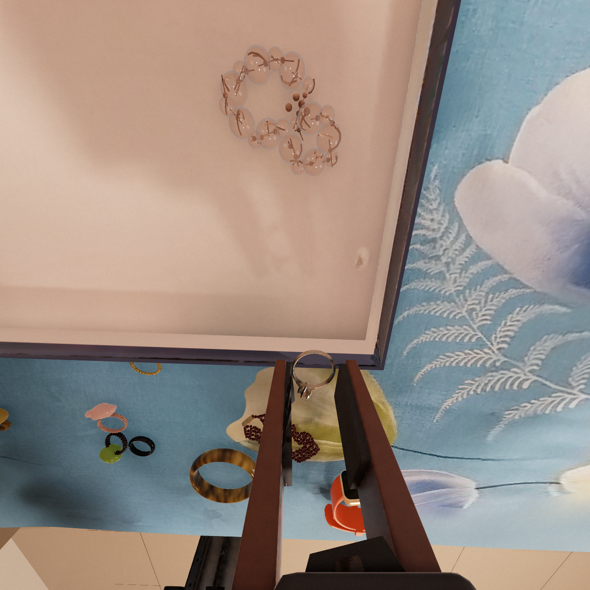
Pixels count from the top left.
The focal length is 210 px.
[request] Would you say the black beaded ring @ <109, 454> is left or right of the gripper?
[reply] left
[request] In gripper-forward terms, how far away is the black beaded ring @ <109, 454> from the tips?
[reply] 1.5 cm
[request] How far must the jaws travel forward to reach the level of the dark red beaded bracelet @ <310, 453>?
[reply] 1.8 cm
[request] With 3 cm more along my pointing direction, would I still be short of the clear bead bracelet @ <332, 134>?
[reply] yep
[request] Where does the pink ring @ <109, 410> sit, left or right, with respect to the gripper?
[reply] left
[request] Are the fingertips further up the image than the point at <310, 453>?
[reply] yep
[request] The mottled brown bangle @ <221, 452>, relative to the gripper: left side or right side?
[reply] left
